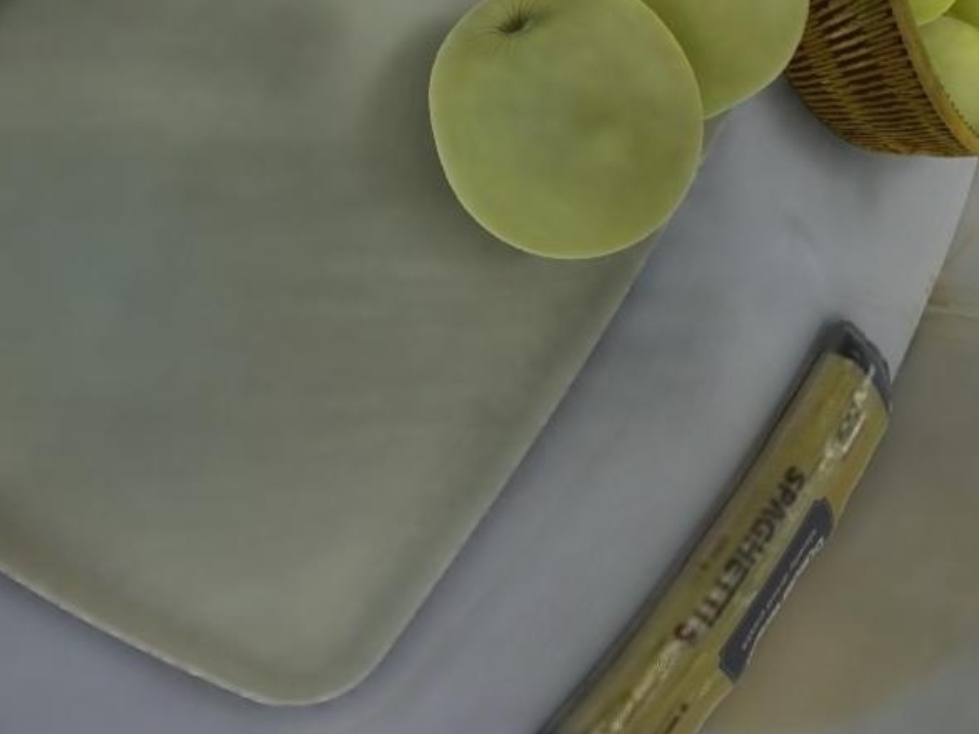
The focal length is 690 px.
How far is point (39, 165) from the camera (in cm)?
14.3
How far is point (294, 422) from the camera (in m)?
0.185
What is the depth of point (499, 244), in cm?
22.0
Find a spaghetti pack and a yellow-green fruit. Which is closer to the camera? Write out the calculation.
Spaghetti pack: at (706, 636), depth ≈ 25.5 cm
Yellow-green fruit: at (559, 57), depth ≈ 14.9 cm
Compare the depths: 14.9 < 25.5
Closer: yellow-green fruit
